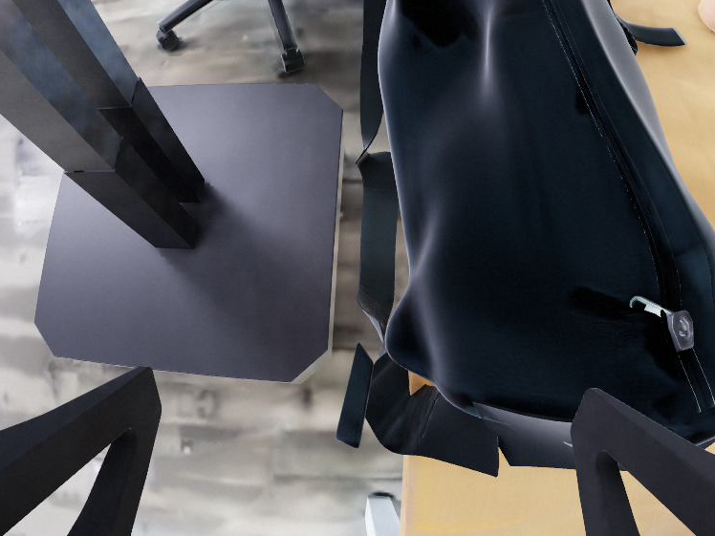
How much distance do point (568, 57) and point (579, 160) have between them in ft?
0.167

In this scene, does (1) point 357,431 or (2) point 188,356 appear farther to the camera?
(2) point 188,356

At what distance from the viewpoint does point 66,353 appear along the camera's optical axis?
83.5cm

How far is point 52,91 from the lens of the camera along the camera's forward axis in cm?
39.7

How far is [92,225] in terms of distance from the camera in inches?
35.41

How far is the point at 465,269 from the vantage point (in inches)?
10.00

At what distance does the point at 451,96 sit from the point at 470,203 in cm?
10.0

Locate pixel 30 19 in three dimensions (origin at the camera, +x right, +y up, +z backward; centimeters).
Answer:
(-34.1, 26.2, -39.1)

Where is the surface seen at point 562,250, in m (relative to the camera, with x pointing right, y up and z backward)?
(0.098, 0.008, -0.221)

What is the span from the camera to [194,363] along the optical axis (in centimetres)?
84.0

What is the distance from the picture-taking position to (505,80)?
24.5cm

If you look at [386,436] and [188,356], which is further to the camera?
[188,356]

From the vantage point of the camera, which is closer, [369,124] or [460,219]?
[460,219]

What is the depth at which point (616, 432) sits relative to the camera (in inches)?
3.41

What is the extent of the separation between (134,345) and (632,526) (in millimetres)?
900

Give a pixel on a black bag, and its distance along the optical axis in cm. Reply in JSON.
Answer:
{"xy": [531, 142], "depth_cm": 23.4}

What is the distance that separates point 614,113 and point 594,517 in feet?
0.598

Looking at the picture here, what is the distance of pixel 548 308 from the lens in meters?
0.211
